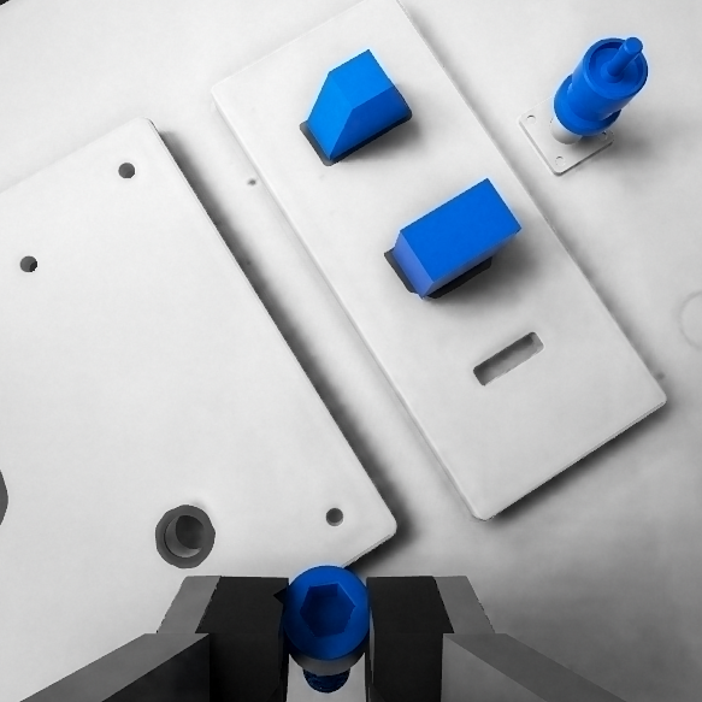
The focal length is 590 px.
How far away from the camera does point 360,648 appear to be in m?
0.080

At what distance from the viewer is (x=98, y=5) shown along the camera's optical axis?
14.7 cm

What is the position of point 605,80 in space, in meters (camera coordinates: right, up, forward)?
(0.052, 0.055, 0.121)

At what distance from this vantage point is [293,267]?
0.460ft

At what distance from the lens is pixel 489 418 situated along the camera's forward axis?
0.129 m

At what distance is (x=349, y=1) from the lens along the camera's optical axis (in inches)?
5.86

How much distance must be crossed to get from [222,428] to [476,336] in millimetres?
59

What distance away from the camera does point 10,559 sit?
0.402ft

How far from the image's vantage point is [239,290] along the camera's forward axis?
0.430ft

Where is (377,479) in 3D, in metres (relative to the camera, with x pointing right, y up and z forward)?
(0.006, -0.029, 0.135)

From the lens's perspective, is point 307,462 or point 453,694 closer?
point 453,694

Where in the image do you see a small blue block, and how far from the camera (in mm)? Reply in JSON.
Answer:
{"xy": [334, 121], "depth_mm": 125}

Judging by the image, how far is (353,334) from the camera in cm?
13.9

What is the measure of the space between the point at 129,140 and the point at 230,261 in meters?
0.037

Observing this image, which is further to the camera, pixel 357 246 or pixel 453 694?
pixel 357 246

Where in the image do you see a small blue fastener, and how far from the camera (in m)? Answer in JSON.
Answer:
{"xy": [336, 617], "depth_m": 0.085}

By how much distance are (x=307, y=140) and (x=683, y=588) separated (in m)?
0.133

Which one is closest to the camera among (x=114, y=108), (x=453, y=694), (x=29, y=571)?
(x=453, y=694)

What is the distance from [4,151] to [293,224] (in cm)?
7.4
